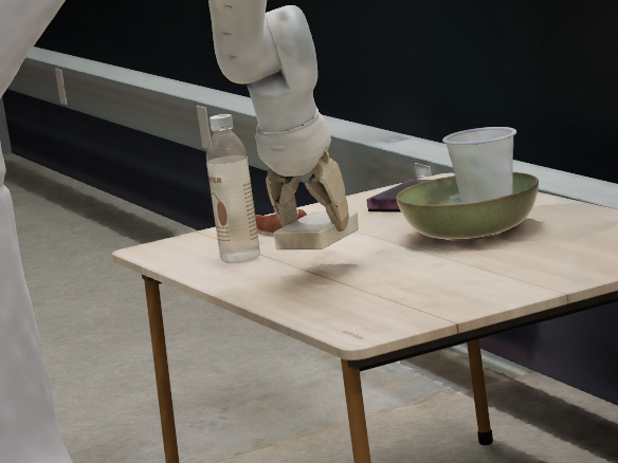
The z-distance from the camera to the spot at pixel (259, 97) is 2.71 m.
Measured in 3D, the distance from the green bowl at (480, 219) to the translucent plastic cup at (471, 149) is 0.10 m.
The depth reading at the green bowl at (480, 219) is 2.86 m.
